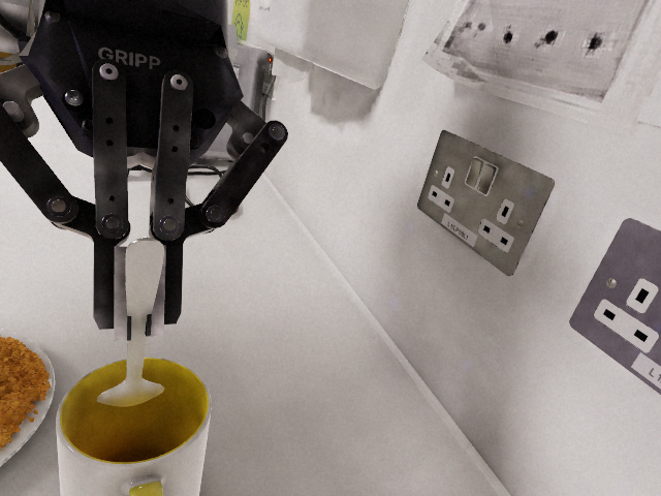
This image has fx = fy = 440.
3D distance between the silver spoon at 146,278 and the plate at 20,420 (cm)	25.5
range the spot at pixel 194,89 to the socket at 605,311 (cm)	28.8
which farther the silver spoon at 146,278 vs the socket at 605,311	socket
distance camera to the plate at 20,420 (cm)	32.1
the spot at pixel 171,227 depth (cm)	17.8
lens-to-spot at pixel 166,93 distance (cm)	17.7
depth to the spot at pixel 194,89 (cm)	19.1
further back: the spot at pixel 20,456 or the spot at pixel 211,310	spot at pixel 211,310
